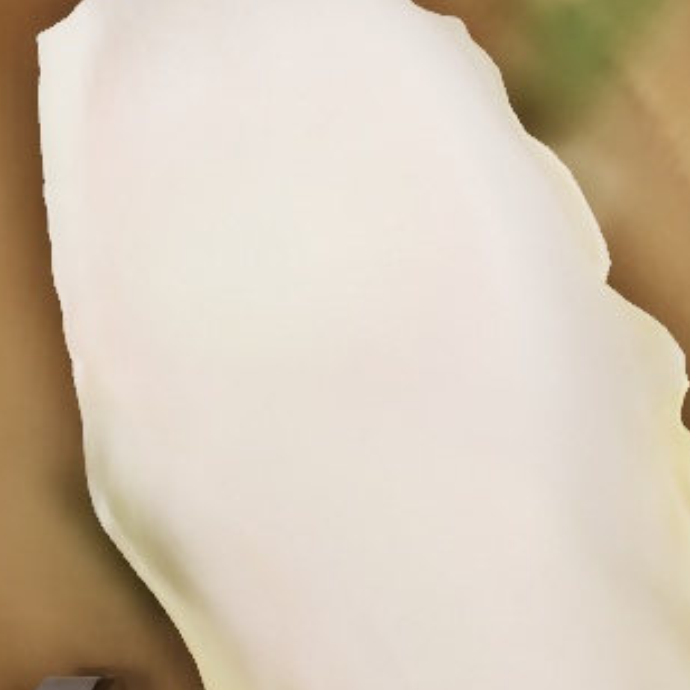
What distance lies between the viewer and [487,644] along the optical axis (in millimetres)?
129

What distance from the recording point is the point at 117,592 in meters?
0.154

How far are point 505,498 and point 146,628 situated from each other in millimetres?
45

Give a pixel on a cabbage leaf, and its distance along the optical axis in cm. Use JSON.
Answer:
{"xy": [357, 229], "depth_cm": 12.2}

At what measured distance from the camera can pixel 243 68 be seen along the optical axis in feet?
0.423

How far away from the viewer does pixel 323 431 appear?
0.418 feet

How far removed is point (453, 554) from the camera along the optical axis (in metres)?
0.128

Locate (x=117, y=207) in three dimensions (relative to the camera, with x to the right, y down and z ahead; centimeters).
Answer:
(-1.8, -1.1, 13.2)

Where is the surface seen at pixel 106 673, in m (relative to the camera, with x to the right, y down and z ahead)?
(-0.023, 0.032, 0.155)

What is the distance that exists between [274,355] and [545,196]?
2.5 centimetres

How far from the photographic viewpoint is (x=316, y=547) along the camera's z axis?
132 mm

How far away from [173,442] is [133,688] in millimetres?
33

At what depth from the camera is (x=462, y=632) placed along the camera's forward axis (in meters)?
0.130

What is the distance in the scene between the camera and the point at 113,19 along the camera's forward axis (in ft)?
0.431
